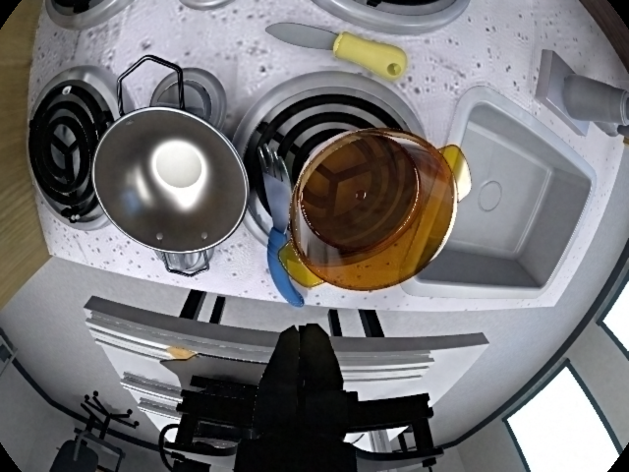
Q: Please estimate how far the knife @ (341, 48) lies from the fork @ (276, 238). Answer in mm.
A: 115 millimetres
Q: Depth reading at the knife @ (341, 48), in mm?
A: 115 millimetres
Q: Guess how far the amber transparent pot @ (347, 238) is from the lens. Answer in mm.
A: 165 millimetres
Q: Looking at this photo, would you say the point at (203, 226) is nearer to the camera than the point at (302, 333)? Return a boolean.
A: false
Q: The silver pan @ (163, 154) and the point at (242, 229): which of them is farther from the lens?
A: the point at (242, 229)
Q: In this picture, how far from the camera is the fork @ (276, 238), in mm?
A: 151 millimetres
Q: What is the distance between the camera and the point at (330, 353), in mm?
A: 98 millimetres
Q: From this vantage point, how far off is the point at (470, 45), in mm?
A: 124 millimetres
